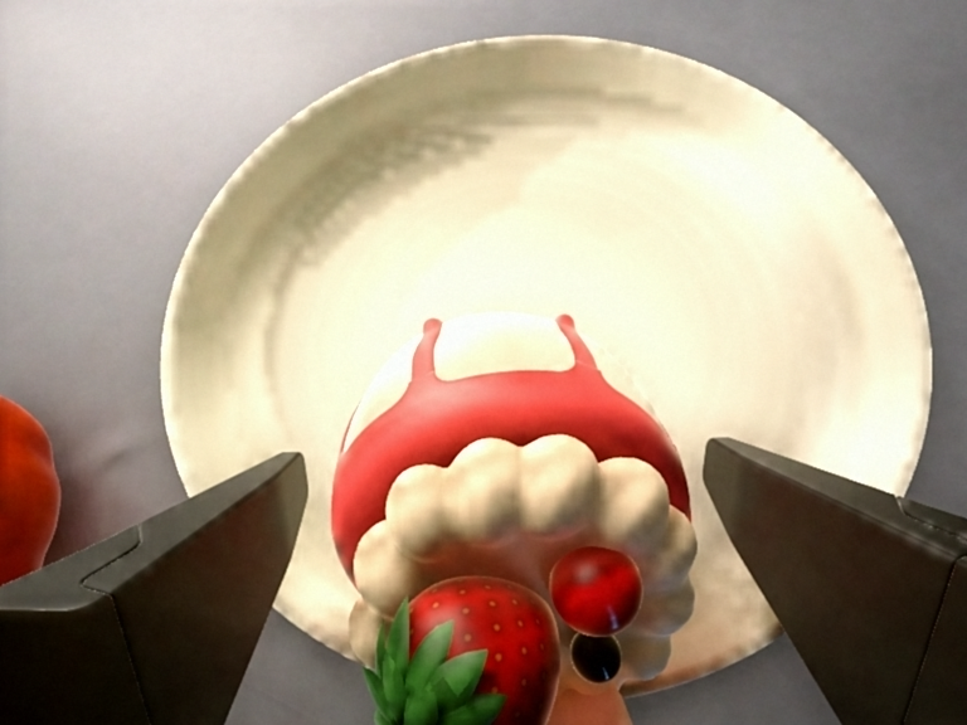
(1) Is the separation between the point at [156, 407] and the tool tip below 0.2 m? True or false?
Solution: true
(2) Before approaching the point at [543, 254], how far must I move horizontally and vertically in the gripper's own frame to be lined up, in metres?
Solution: right 0.018 m / up 0.035 m
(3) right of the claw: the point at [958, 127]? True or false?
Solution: true
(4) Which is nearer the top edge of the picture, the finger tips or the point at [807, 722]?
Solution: the finger tips
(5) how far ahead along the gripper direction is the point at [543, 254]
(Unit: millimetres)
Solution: 78 mm
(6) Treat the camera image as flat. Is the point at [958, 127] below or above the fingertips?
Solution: above
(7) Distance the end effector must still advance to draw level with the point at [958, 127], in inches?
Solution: 3.9 in
